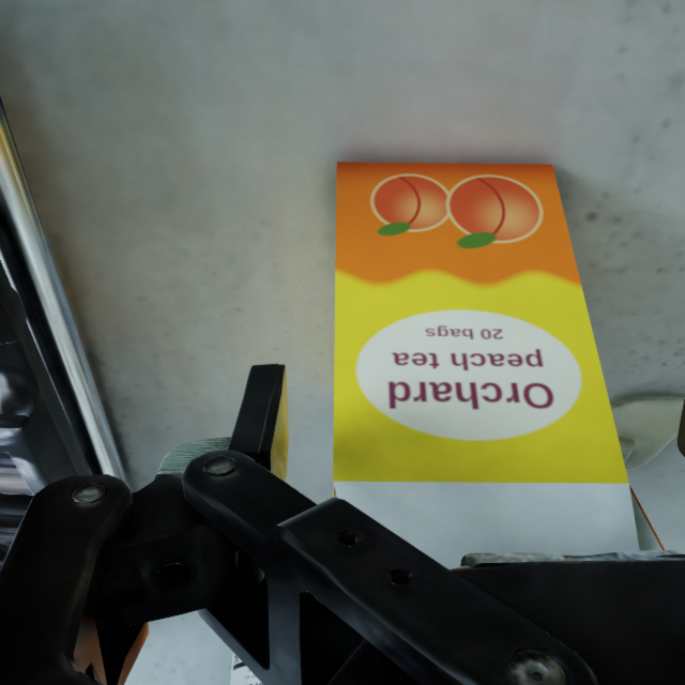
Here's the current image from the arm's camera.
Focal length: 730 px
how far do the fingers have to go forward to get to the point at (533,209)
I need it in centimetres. 5.7 centimetres
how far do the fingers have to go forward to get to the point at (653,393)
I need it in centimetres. 14.4 centimetres
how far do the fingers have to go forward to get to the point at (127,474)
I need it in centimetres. 19.4 centimetres
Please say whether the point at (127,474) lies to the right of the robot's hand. No
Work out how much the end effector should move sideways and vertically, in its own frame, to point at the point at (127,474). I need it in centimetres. Left: 14.9 centimetres, down: 15.4 centimetres
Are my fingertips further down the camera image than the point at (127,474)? No
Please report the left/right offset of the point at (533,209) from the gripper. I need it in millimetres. Right: 26 millimetres
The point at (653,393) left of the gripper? No
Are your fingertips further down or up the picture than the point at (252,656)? Up
